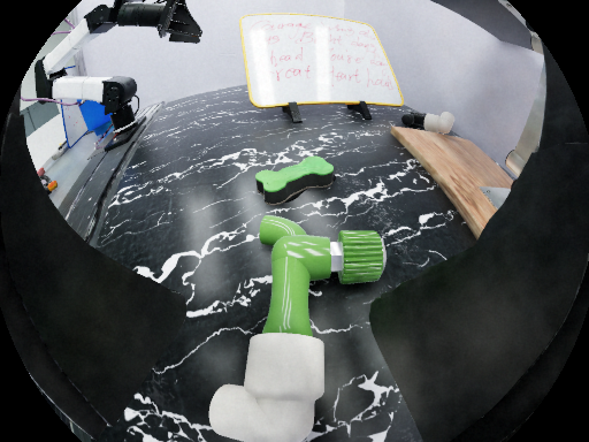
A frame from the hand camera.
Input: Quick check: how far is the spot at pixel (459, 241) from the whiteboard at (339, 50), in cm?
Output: Estimated: 44.8cm.
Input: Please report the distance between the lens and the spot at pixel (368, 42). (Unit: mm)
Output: It's 369mm away.
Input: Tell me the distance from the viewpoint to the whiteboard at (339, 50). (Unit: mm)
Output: Around 355mm.
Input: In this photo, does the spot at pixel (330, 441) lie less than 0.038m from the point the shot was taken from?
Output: no
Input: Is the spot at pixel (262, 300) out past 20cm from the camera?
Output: no
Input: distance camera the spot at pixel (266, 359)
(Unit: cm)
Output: Maybe 7.4cm.
